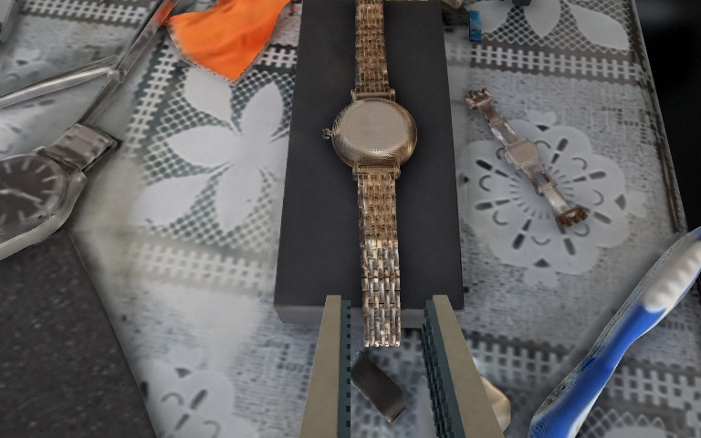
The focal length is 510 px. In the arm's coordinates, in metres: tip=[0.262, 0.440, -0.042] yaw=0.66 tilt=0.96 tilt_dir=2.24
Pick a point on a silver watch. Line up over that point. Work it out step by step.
Silver watch: at (44, 204)
Going straight down, the gripper lands at: (384, 338)
Gap right in the picture ≈ -0.140 m
Gap up in the picture ≈ 0.062 m
Picture right, in the arm's axes = (cos(yaw), sin(yaw)) = (cos(0.66), sin(0.66)) = (0.790, 0.613)
Picture up, in the arm's axes = (-sin(yaw), cos(yaw)) = (-0.613, 0.790)
Move = gap right * picture right + gap up * picture up = -0.140 * (0.790, 0.613) + 0.062 * (-0.613, 0.790) = (-0.149, -0.037) m
New position = tip + move = (0.262, 0.440) + (-0.149, -0.037) = (0.113, 0.403) m
Distance to move = sqrt((-0.149)^2 + (-0.037)^2) = 0.154 m
Lined up before moving (within 0.02 m)? 0.154 >= 0.02, so no
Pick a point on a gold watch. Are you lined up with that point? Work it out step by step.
Gold watch: at (356, 135)
Going straight down, the gripper lands at: (384, 338)
Gap right in the picture ≈ -0.009 m
Gap up in the picture ≈ 0.077 m
Picture right, in the arm's axes = (cos(yaw), sin(yaw)) = (cos(0.66), sin(0.66)) = (0.790, 0.613)
Picture up, in the arm's axes = (-sin(yaw), cos(yaw)) = (-0.613, 0.790)
Move = gap right * picture right + gap up * picture up = -0.009 * (0.790, 0.613) + 0.077 * (-0.613, 0.790) = (-0.054, 0.055) m
New position = tip + move = (0.262, 0.440) + (-0.054, 0.055) = (0.208, 0.495) m
Distance to move = sqrt((-0.054)^2 + 0.055^2) = 0.077 m
Lined up (within 0.02 m)? 0.077 >= 0.02, so no
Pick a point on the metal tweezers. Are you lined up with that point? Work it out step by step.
Metal tweezers: at (18, 94)
Going straight down, the gripper lands at: (384, 338)
Gap right in the picture ≈ -0.178 m
Gap up in the picture ≈ 0.132 m
Picture right, in the arm's axes = (cos(yaw), sin(yaw)) = (cos(0.66), sin(0.66)) = (0.790, 0.613)
Picture up, in the arm's axes = (-sin(yaw), cos(yaw)) = (-0.613, 0.790)
Move = gap right * picture right + gap up * picture up = -0.178 * (0.790, 0.613) + 0.132 * (-0.613, 0.790) = (-0.222, -0.005) m
New position = tip + move = (0.262, 0.440) + (-0.222, -0.005) = (0.040, 0.435) m
Distance to move = sqrt((-0.222)^2 + (-0.005)^2) = 0.222 m
Lined up (within 0.02 m)? 0.222 >= 0.02, so no
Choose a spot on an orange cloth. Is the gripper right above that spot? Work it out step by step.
Orange cloth: at (231, 46)
Going straight down, the gripper lands at: (384, 338)
Gap right in the picture ≈ -0.074 m
Gap up in the picture ≈ 0.164 m
Picture right, in the arm's axes = (cos(yaw), sin(yaw)) = (cos(0.66), sin(0.66)) = (0.790, 0.613)
Picture up, in the arm's axes = (-sin(yaw), cos(yaw)) = (-0.613, 0.790)
Move = gap right * picture right + gap up * picture up = -0.074 * (0.790, 0.613) + 0.164 * (-0.613, 0.790) = (-0.159, 0.084) m
New position = tip + move = (0.262, 0.440) + (-0.159, 0.084) = (0.103, 0.524) m
Distance to move = sqrt((-0.159)^2 + 0.084^2) = 0.180 m
Lined up (within 0.02 m)? 0.180 >= 0.02, so no
